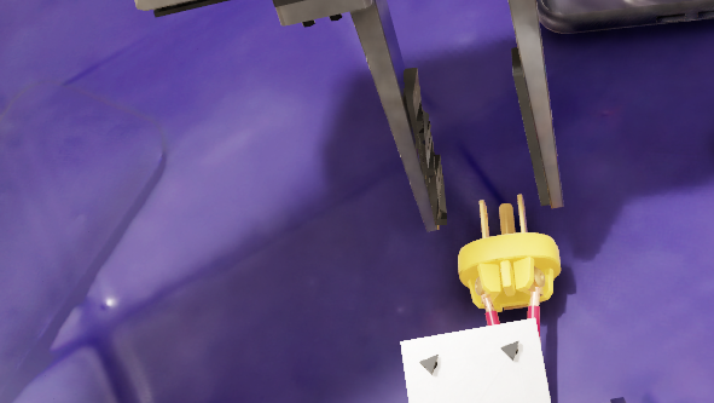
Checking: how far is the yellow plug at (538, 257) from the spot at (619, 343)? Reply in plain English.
They're about 3.8 centimeters apart.
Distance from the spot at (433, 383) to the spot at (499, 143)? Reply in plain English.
Roughly 19.8 centimeters in a straight line.
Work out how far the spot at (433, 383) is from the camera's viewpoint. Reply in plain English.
Depth: 21.7 centimeters.
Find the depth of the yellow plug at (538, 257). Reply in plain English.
About 35.1 centimeters from the camera.
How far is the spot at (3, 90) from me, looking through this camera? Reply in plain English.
I'd say 48.7 centimeters.
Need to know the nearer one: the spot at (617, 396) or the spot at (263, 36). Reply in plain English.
That's the spot at (617, 396).
